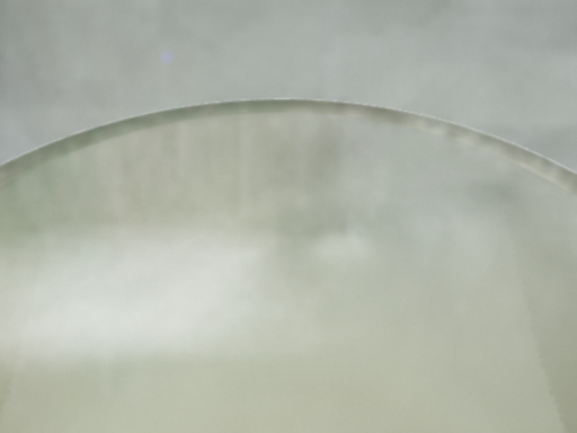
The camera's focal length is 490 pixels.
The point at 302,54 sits 16.7 centimetres from the camera.
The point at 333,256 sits 7.6 centimetres from the camera.
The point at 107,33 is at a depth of 16.7 centimetres.
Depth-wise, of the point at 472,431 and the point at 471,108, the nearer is the point at 472,431.
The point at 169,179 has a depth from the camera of 6.6 centimetres.
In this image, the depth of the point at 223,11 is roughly 16.0 centimetres.
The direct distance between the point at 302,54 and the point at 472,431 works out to 13.0 centimetres.
